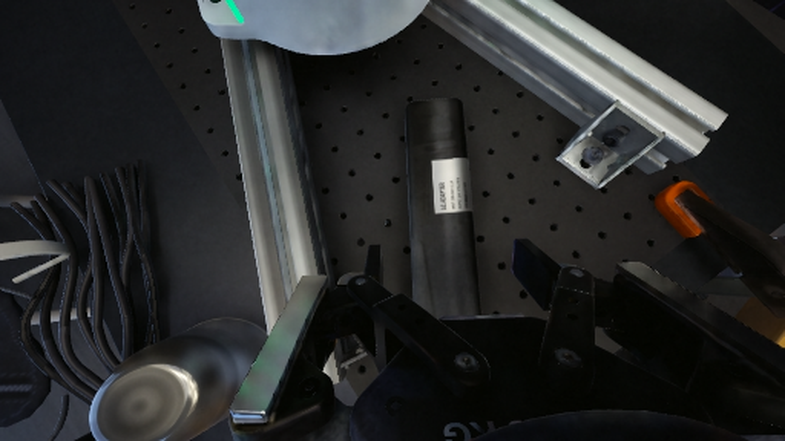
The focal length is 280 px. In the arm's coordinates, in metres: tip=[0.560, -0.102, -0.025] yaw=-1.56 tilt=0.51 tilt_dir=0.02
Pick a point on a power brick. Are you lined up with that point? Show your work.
Power brick: at (437, 121)
Going straight down, the gripper lands at: (441, 251)
Offset right in the picture ≈ 0.004 m
Offset up in the picture ≈ 0.094 m
Picture right, in the arm's axes = (cos(yaw), sin(yaw)) = (cos(-1.56), sin(-1.56)) = (0.011, -1.000)
Picture up, in the arm's axes = (-sin(yaw), cos(yaw)) = (1.000, 0.011)
Move = offset right · picture right + offset up · picture up = 0.004 · (0.011, -1.000) + 0.094 · (1.000, 0.011) = (0.094, -0.003) m
Target = tip + move = (0.560, -0.102) + (0.094, -0.003) = (0.654, -0.105) m
Length of the move = √(0.094² + (-0.003)²) = 0.094 m
Lined up (within 0.02 m)? 0.094 ≥ 0.02, so no
